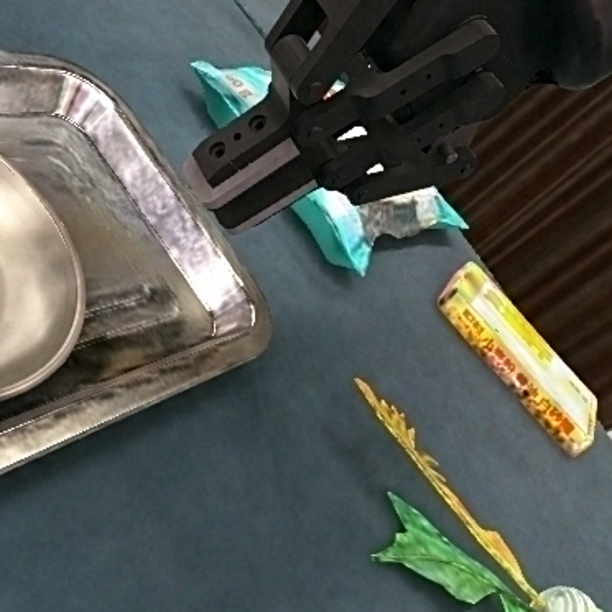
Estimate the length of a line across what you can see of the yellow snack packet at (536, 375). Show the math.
Physical size ≈ 15.2 cm
Edges: (451, 279), (593, 439)
Size in pixels = sqrt((593 - 451)^2 + (439 - 279)^2) = 214 px
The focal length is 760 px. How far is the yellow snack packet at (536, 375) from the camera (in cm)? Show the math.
Depth = focal length * physical size / size in pixels = 760 * 15.2 / 214 = 54.0 cm
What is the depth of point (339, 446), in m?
0.378
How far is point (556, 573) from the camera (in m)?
0.443
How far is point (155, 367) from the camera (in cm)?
29.7
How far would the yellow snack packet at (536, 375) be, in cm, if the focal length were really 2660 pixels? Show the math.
Depth = focal length * physical size / size in pixels = 2660 * 15.2 / 214 = 188.9 cm
